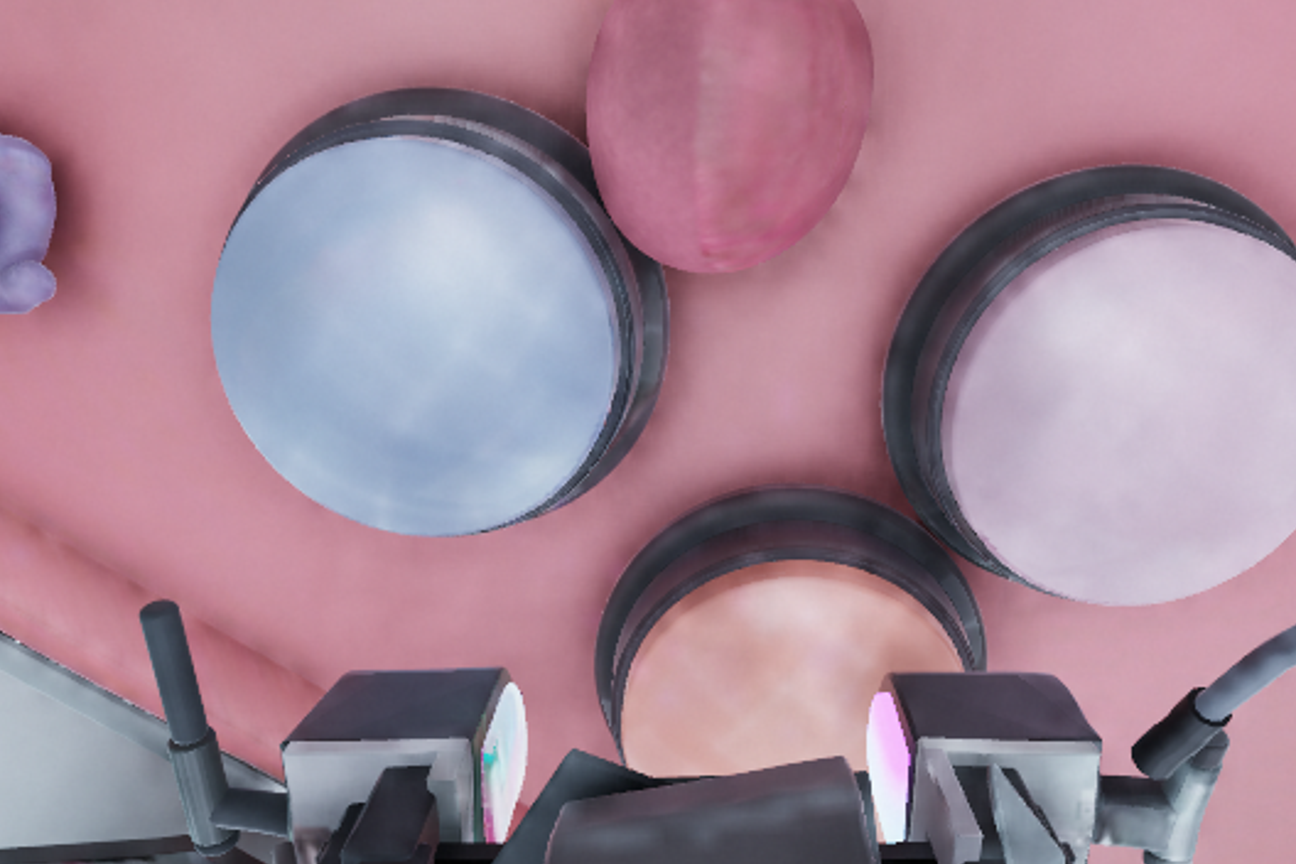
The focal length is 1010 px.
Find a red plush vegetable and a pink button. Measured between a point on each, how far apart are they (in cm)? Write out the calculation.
Red plush vegetable: at (717, 168), depth ≈ 15.8 cm
Pink button: at (1127, 430), depth ≈ 17.5 cm
Offset in the image plane ≈ 8.2 cm
Depth offset = 17.5 - 15.8 = 1.7 cm
Distance = √(offset in the image plane² + depth offset²) = √(8.2² + 1.7²) = 8.4 cm
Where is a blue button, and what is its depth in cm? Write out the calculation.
Location: (438, 386)
Edge pixels: (310, 123), (557, 509)
Apparent size = √((557 - 310)² + (509 - 123)²) = 458 px
Actual size ≈ 8.6 cm
Distance = focal length · actual size / apparent size = 1010 · 8.6 / 458 = 19.0 cm
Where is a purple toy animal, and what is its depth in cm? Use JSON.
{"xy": [6, 229], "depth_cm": 19.0}
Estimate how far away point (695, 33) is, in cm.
15.2
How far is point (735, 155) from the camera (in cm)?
15.7
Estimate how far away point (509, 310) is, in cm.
17.1
